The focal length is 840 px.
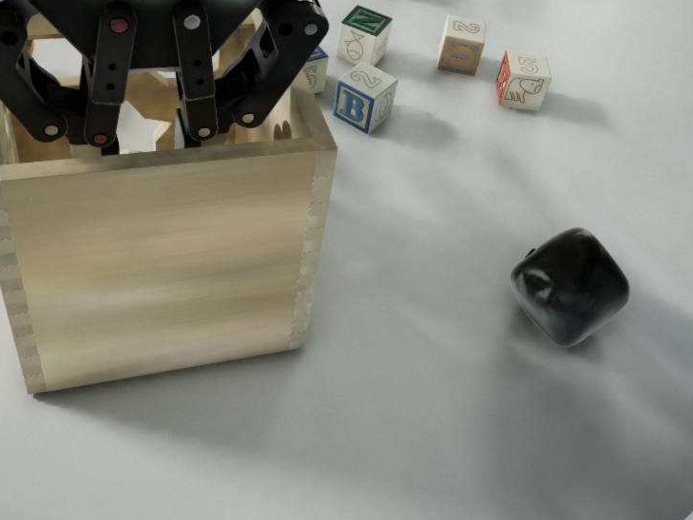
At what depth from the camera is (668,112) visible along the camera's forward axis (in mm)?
640

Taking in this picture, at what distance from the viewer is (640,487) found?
0.420 meters

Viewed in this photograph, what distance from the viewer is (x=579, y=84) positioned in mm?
649

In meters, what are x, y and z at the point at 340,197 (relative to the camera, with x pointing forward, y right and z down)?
(0.528, -0.004, -0.040)

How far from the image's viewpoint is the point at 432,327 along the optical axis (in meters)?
0.469

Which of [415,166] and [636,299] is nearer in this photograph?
[636,299]

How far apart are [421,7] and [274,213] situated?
0.393m

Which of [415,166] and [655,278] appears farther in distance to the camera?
[415,166]

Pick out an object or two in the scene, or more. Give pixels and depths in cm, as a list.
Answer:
- letter cube [465,31]: 61.9 cm

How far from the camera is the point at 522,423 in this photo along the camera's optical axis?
43.5cm

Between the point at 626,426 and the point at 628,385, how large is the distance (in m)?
0.027

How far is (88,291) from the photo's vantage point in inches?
14.27

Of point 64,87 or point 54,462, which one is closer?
point 64,87

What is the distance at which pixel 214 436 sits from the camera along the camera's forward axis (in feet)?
1.331

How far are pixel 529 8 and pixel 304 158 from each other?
0.447 metres

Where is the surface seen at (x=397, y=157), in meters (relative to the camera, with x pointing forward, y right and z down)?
(0.562, 0.034, -0.069)

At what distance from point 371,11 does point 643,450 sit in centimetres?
36.4

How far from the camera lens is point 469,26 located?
0.625 m
